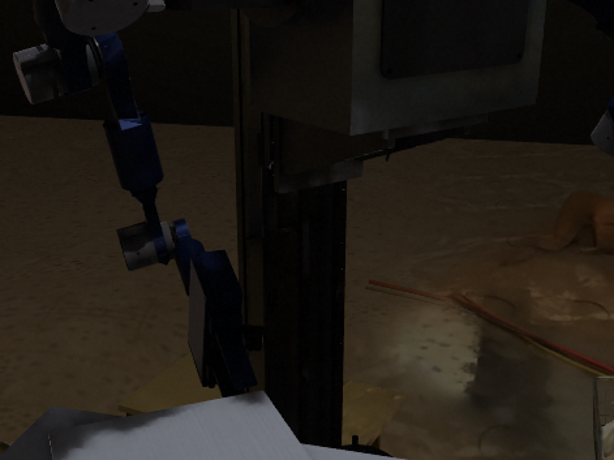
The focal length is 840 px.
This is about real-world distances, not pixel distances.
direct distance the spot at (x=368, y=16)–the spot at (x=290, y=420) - 69.9 centimeters
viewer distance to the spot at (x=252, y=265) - 115.9 centimeters
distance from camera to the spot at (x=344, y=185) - 117.5 centimeters
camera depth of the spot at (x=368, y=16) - 79.7 centimeters
